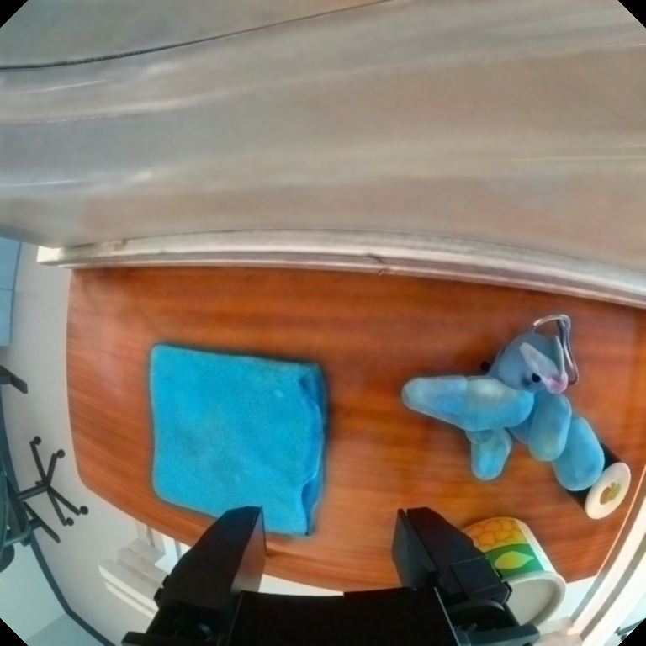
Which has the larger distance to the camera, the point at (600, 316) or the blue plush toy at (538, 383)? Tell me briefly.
The point at (600, 316), I'd say.
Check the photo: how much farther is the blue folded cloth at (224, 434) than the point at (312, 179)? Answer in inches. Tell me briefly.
Roughly 3.3 inches farther from the camera.
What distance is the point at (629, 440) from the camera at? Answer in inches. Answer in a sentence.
It's about 4.3 inches away.
